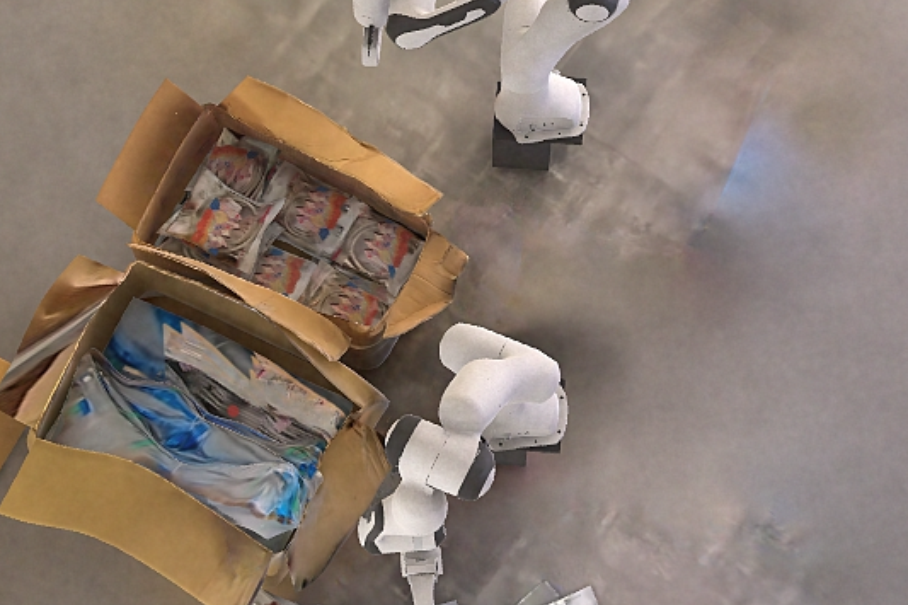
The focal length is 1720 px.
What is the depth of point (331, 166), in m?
3.980
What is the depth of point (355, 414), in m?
3.884
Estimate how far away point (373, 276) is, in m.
4.153
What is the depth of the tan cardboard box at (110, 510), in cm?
383.3
